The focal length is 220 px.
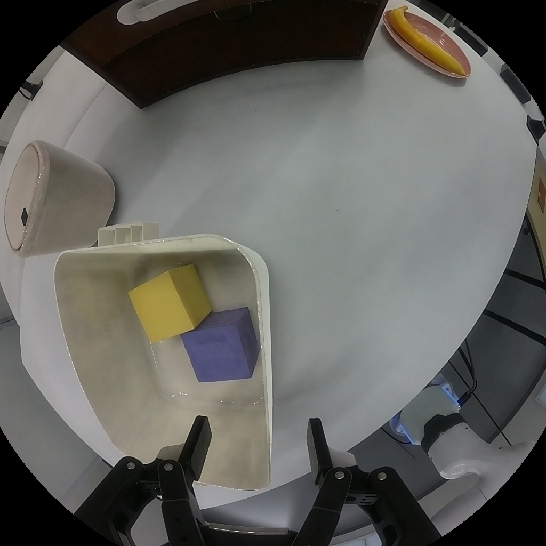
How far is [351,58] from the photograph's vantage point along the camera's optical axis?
19.1cm

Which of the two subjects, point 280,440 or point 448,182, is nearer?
point 448,182

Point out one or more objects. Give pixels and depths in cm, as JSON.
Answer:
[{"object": "yellow block", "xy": [160, 311], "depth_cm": 19.0}, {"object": "white trash bin", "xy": [53, 215], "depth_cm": 13.9}, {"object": "purple cube", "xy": [235, 351], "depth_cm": 19.4}]

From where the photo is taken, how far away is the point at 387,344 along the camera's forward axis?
0.816 ft

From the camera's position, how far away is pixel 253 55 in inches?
7.07

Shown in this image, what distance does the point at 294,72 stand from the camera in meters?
0.21

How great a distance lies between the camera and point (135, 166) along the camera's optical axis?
0.24 meters

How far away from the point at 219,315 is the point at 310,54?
0.37 metres

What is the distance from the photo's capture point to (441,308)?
23.8 cm

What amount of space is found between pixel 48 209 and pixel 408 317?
0.44m

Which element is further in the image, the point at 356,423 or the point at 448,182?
the point at 356,423

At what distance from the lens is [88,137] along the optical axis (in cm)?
23.2

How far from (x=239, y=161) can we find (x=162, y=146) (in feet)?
0.38

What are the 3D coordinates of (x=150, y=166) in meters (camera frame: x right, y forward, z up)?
(-0.166, 0.235, 0.145)

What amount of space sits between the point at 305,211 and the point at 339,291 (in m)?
0.10

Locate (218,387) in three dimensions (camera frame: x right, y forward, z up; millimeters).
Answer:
(-76, 267, -161)

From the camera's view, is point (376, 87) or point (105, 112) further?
point (105, 112)

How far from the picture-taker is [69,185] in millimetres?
147
